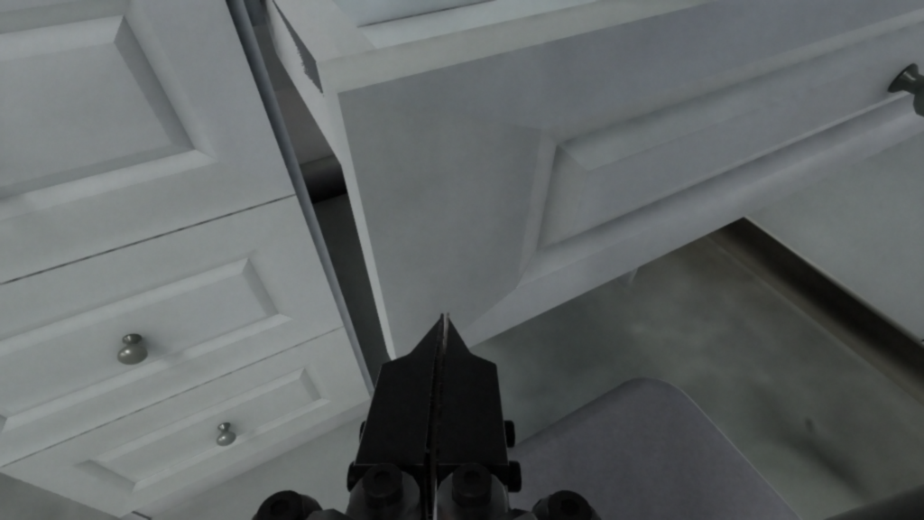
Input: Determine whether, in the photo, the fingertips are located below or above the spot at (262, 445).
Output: In the photo, the fingertips are above the spot at (262, 445).
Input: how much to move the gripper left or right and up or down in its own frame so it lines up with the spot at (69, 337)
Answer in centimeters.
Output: The sideways and vertical offset from the gripper's axis to the spot at (69, 337) is 34.8 cm to the left and 15.2 cm down.
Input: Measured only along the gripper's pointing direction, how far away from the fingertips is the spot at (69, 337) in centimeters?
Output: Around 22.2 cm forward.
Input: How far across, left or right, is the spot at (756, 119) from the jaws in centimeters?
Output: 13.2 cm to the right to line up with the spot at (756, 119).
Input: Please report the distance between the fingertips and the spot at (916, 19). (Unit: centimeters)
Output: I estimate 26.6 cm.
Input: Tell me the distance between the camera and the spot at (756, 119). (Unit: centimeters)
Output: About 19.0 cm from the camera.
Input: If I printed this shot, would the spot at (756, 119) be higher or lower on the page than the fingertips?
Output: The spot at (756, 119) is higher in the shot.
